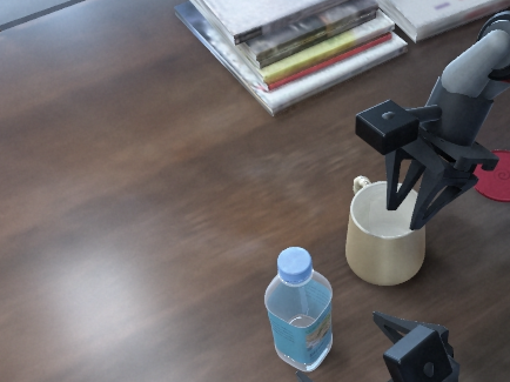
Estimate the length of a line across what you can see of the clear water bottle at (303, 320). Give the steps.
Physical size ~ 6.1 cm
Edges: (270, 320), (331, 320)
Size in the image = 331 - 270 = 61 px
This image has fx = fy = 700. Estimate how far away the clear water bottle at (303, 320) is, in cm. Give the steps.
Depth = focal length * physical size / size in the image = 700 * 6.1 / 61 = 70.0 cm
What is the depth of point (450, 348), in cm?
61.2
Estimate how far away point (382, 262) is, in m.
0.77
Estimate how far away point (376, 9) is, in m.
1.02
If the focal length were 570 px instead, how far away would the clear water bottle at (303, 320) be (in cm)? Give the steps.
Depth = focal length * physical size / size in the image = 570 * 6.1 / 61 = 57.0 cm
